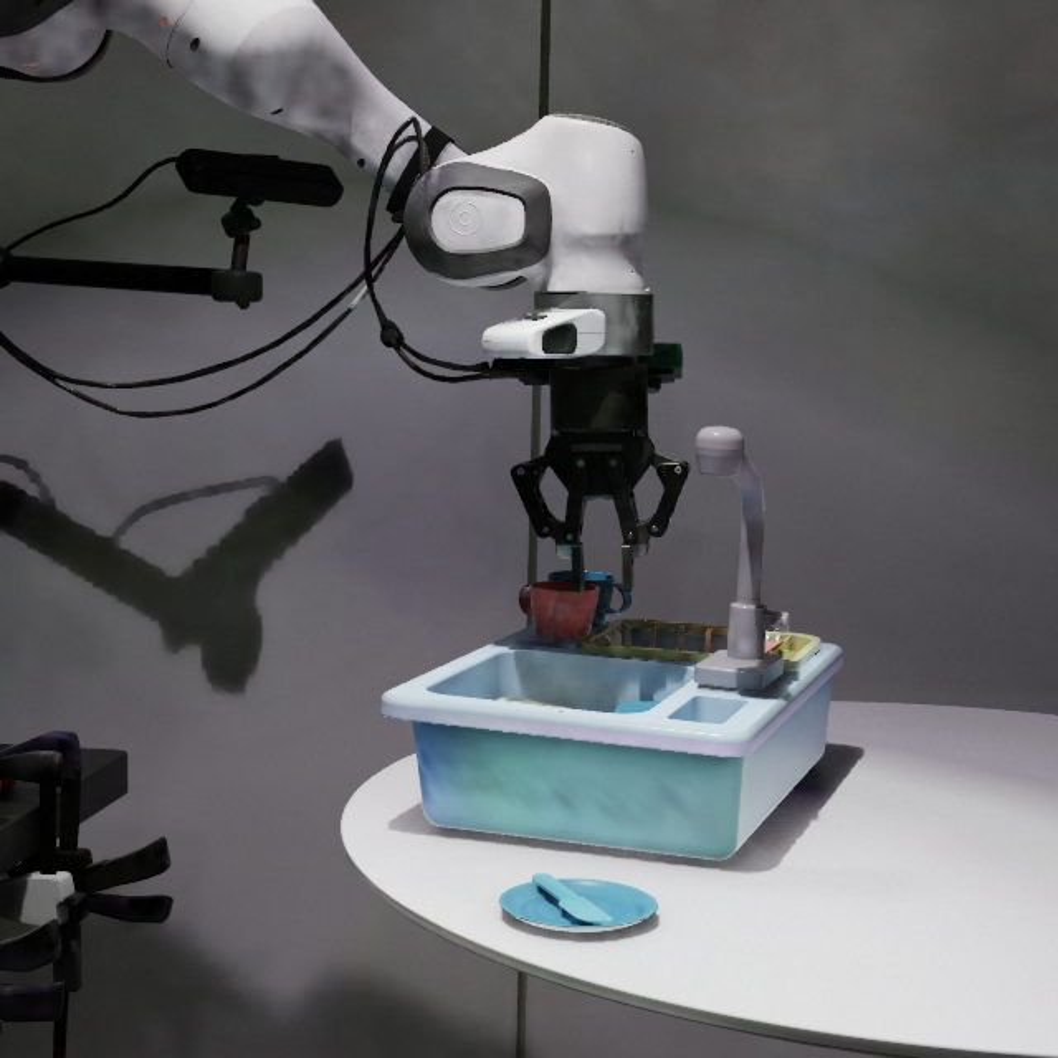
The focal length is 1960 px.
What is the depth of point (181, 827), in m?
2.284
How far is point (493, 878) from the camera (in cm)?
130.1
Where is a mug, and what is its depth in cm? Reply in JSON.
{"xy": [561, 617], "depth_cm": 160.7}
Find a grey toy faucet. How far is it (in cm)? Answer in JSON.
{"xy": [748, 648], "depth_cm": 148.3}
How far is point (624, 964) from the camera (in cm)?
113.8
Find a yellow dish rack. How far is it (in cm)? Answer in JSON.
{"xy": [680, 627], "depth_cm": 168.4}
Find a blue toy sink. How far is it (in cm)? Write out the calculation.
Pixel: (589, 695)
Opposite edges: (414, 678), (804, 701)
Size in pixels = sqrt((804 - 414)^2 + (701 - 678)^2) = 391 px
Real size: about 28.8 cm
Distance = focal length * real size / size in pixels = 1960 * 28.8 / 391 = 144.4 cm
